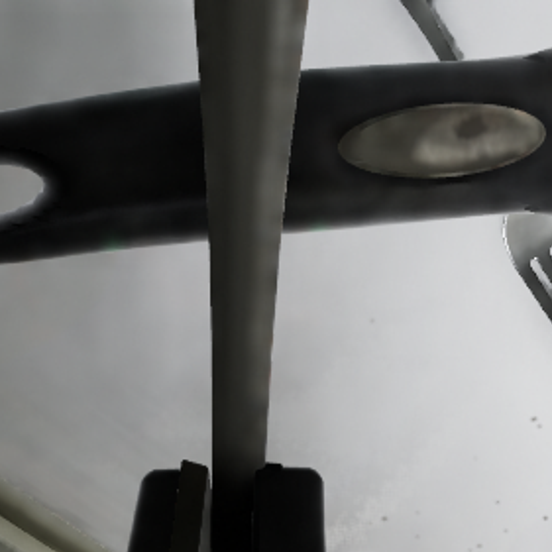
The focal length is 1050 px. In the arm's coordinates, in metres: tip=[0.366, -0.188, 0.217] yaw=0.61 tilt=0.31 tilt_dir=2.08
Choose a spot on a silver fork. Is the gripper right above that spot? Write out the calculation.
Silver fork: at (529, 228)
Where the gripper would land: (249, 194)
Gap right in the picture: about 0.087 m
Gap up in the picture: about -0.011 m
Picture right, in the arm's axes = (cos(yaw), sin(yaw)) = (cos(0.61), sin(0.61)) = (0.820, 0.573)
Picture up, in the arm's axes = (-sin(yaw), cos(yaw)) = (-0.573, 0.820)
Move = gap right * picture right + gap up * picture up = 0.087 * (0.820, 0.573) + (-0.011) * (-0.573, 0.820) = (0.078, 0.041) m
Goal = tip + move = (0.366, -0.188) + (0.078, 0.041) = (0.444, -0.147) m
Distance to move = sqrt(0.078^2 + 0.041^2) = 0.088 m
Lined up (within 0.02 m)? 0.088 >= 0.02, so no
